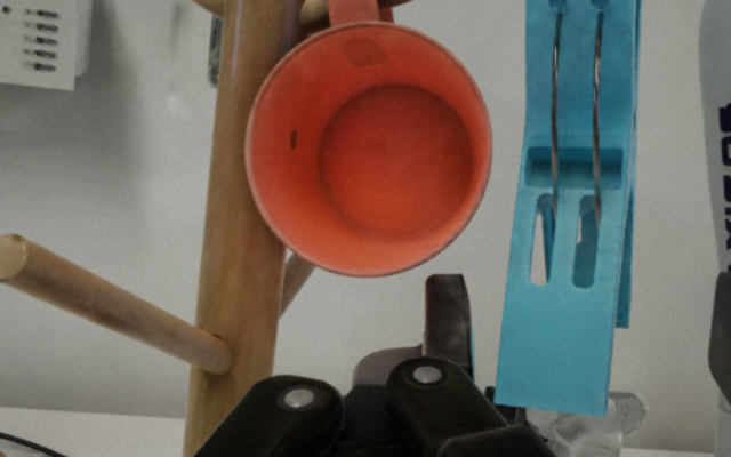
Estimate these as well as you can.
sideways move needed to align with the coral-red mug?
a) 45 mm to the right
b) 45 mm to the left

b

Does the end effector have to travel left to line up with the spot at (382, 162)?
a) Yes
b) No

a

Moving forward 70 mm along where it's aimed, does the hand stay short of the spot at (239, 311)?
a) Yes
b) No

b

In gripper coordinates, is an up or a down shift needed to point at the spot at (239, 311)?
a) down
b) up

a

